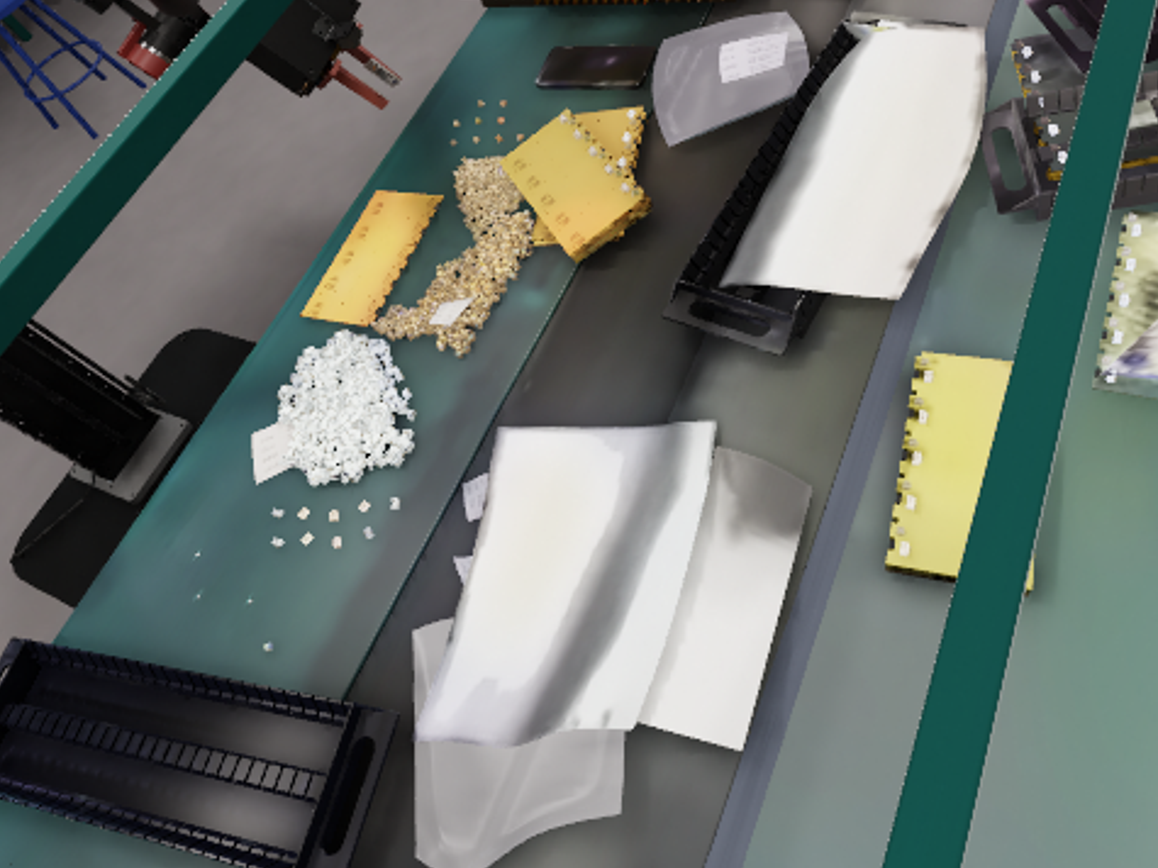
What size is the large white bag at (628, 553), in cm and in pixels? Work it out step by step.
Real size ≈ 29.0 cm
Edge pixels: (581, 728), (664, 424)
Size in the image = √((664 − 581)² + (728 − 424)²) = 315 px
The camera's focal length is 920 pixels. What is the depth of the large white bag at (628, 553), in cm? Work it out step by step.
Distance from the camera = focal length × real size / size in the image = 920 × 29.0 / 315 = 84.7 cm
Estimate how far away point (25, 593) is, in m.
2.030
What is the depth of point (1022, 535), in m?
0.295
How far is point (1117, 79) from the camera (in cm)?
38.5
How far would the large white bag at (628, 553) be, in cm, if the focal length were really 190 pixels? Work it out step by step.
Distance from the camera = focal length × real size / size in the image = 190 × 29.0 / 315 = 17.5 cm
